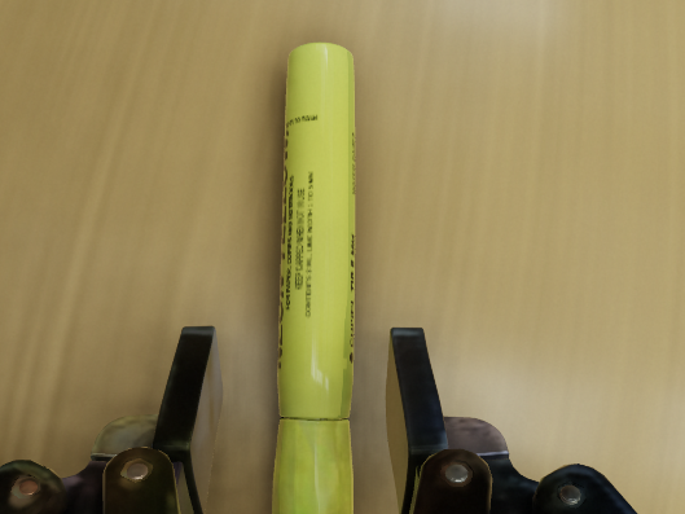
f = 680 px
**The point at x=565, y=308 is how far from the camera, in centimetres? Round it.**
17

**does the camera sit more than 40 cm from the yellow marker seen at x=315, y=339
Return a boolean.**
false

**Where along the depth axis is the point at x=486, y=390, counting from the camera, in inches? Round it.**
7

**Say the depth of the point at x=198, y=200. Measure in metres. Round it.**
0.17

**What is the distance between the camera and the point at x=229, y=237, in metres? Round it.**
0.17

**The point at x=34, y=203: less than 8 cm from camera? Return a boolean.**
false

